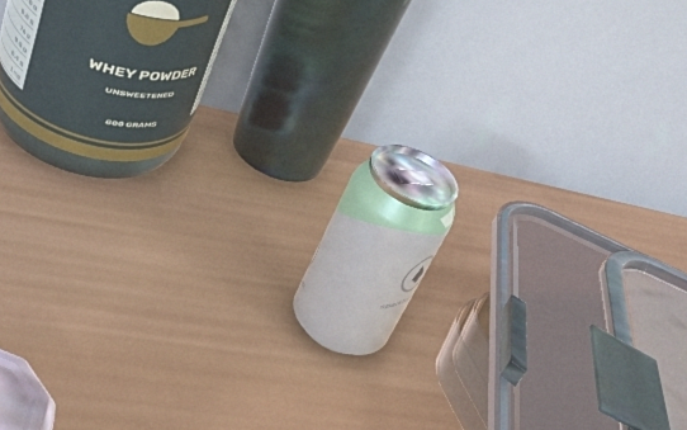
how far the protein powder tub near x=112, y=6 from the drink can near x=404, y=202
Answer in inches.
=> 8
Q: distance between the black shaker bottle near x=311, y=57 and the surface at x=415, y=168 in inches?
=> 5
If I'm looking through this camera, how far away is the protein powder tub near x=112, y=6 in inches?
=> 25
